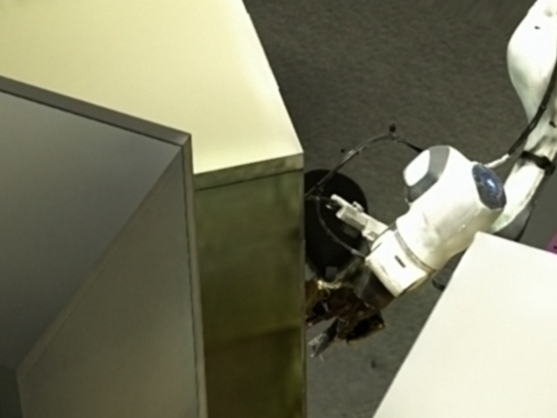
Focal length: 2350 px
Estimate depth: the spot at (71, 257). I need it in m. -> 1.93
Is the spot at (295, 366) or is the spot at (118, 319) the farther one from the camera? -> spot at (295, 366)
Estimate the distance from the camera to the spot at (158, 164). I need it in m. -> 2.01
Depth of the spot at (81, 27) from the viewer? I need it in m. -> 2.85
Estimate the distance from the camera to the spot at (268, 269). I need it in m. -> 2.80
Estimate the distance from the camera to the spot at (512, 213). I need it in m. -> 3.17
